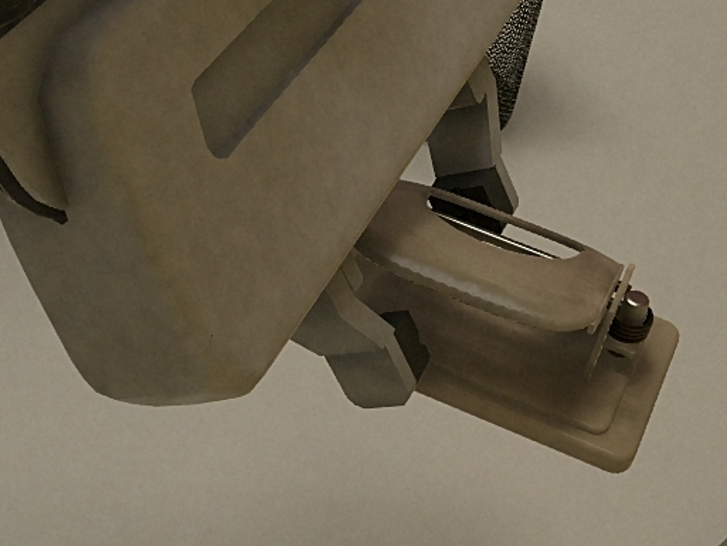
Input: Which is farther out, the spot at pixel (237, 299) or the spot at pixel (457, 400)?
Output: The spot at pixel (457, 400) is the farther one.
Input: Which is farther out, the hole punch near (564, 343) or the spot at pixel (114, 27)?
Output: The hole punch near (564, 343) is the farther one.
Input: Not the pixel distance, the real one: how far is the hole punch near (564, 343) from the spot at pixel (381, 351), in m?
Output: About 0.058 meters apart.
Input: Length of the straight line joining the spot at pixel (114, 27) and the spot at pixel (373, 336), in m?
Output: approx 0.102 meters
Input: Quick one: depth of the spot at pixel (527, 372), in m?
Output: The camera is 0.342 meters from the spot at pixel (527, 372).
